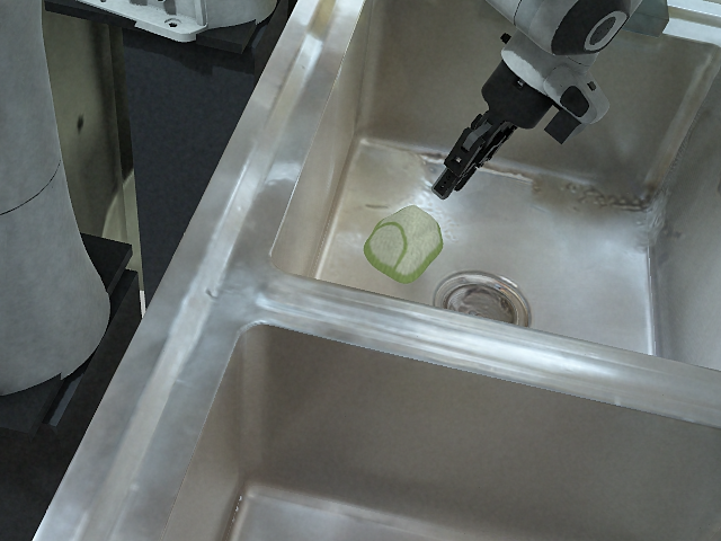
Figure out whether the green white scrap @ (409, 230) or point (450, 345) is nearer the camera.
Of point (450, 345) and the green white scrap @ (409, 230), nearest the camera position is point (450, 345).
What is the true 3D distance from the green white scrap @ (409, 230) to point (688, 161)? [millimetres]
The Euclidean distance from the green white scrap @ (409, 230) to point (688, 161) measures 337 mm.
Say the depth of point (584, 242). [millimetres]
The depth of point (584, 242) is 1073 mm.
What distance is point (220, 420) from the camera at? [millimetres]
From the lens, point (220, 420) is about 606 mm away.
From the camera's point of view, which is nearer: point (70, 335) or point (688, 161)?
Checking point (70, 335) against point (688, 161), the one with less depth is point (70, 335).
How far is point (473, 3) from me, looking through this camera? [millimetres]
The estimated depth of point (473, 3) from the camera is 994 mm.
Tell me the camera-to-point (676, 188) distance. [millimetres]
Measured from the camera, point (676, 188) is 1026 mm away.
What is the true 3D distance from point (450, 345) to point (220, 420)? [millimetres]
Measured point to point, point (450, 345) and point (220, 420) are 174 mm apart.
